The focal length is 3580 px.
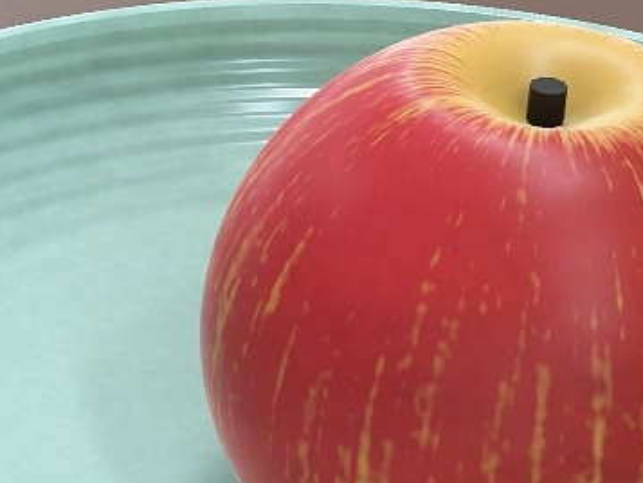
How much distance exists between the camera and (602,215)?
1.263 feet

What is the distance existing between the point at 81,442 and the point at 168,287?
1.56 inches

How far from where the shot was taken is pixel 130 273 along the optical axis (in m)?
0.482

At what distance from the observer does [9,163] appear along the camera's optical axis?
1.630ft

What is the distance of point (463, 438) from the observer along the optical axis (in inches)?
15.10

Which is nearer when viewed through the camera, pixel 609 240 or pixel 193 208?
pixel 609 240

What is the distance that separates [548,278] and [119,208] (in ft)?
0.409

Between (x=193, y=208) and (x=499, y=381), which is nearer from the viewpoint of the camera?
(x=499, y=381)

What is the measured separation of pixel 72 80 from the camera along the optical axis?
505mm

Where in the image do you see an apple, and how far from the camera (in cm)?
[618,246], 38.4 cm

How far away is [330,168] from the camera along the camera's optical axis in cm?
39.6

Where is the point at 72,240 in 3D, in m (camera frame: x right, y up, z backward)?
(-0.034, 0.000, -0.488)

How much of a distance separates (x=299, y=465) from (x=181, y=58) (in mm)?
128

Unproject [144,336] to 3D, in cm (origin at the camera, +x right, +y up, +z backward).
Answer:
(-2.3, -1.2, -46.9)

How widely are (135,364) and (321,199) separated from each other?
0.075 m

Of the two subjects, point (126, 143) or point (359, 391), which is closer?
point (359, 391)

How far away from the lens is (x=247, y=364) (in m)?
0.399

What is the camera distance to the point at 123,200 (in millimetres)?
497
